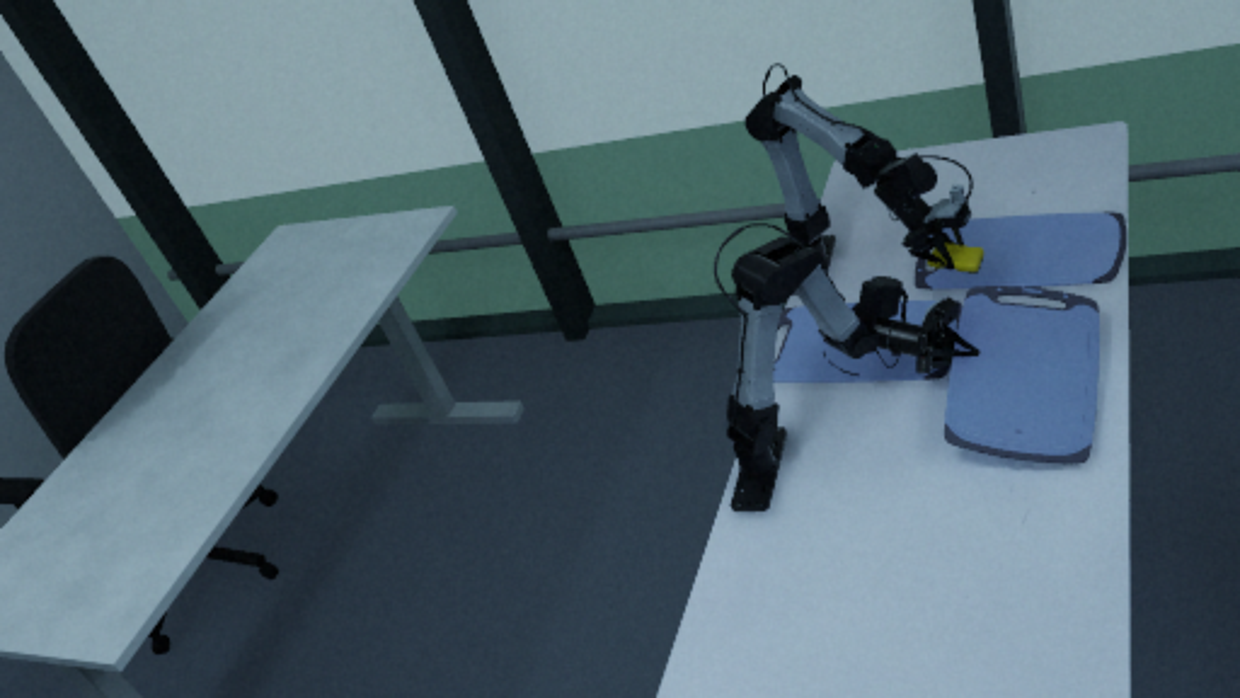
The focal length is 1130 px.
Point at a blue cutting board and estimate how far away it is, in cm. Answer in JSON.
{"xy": [1042, 381], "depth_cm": 193.1}
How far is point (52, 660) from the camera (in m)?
2.311
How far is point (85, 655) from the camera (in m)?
2.267
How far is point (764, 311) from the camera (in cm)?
187.2
